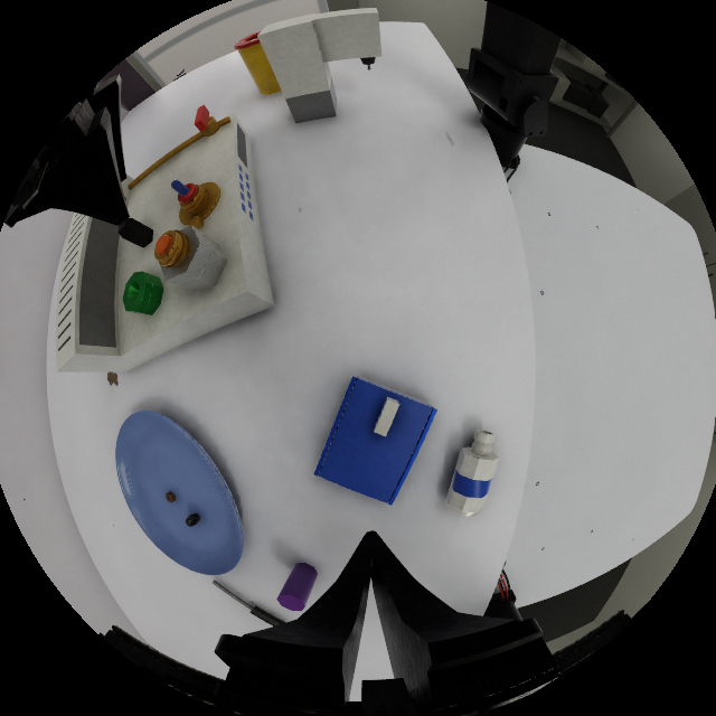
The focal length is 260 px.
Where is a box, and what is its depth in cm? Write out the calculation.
Location: (378, 457)
Endpoints: (333, 424), (416, 457)
Span in the image = sqrt((416 - 333)^2 + (457 - 424)^2) = 89 px
True span: about 6.0 cm
Distance from the camera = focal length * true span / span in the image = 260 * 6.0 / 89 = 17.5 cm
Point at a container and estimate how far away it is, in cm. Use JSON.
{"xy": [481, 473], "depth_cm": 15.3}
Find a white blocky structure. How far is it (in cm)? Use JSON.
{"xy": [298, 67], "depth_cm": 13.0}
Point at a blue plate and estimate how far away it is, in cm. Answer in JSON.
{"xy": [154, 457], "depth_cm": 21.0}
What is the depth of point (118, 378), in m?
0.225
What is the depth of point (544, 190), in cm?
22.6
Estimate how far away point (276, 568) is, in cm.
19.6
